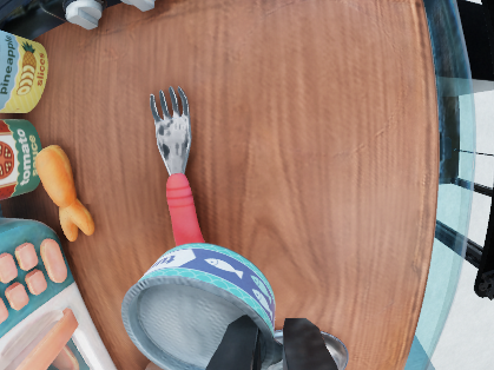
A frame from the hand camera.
fingertip-to-orange toy at (72, 210) lateral offset (centimetres; positive means right): -15.2
the stove knob at (76, 10) range from camera (centimetres): 12.3
end effector move to the red handled fork (L/R, U/D, F/B) (centimetres; count right and down and forward as positive): (-5.8, -3.9, +6.3)
left-right and up-down from the gripper's centerline to the stove knob at (76, 10) (centimetres; positive means right and down): (-13.3, -16.7)
gripper advance to level with the orange toy at (72, 210) (centimetres): 6.6
